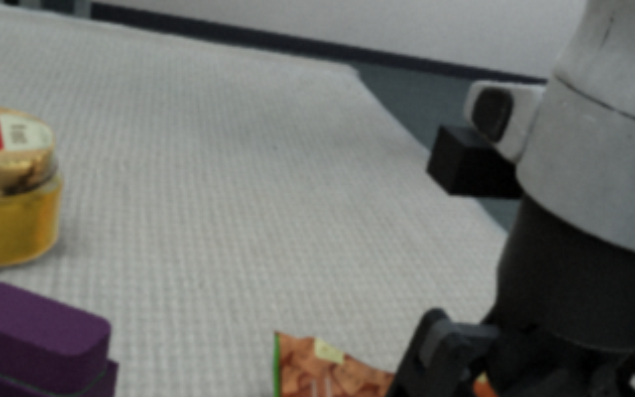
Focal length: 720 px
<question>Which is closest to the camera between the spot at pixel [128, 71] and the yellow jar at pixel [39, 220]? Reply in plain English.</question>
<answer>The yellow jar at pixel [39, 220] is closer.</answer>
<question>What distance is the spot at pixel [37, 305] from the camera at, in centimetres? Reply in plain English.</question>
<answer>31.7cm or so.</answer>
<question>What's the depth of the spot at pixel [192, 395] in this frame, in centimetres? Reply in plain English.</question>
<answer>That's 40.0cm.</answer>
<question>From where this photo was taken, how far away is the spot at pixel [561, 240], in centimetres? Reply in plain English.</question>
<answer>The camera is 26.9cm from the spot at pixel [561, 240].</answer>
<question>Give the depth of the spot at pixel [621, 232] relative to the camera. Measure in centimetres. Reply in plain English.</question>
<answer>Depth: 24.8cm.</answer>
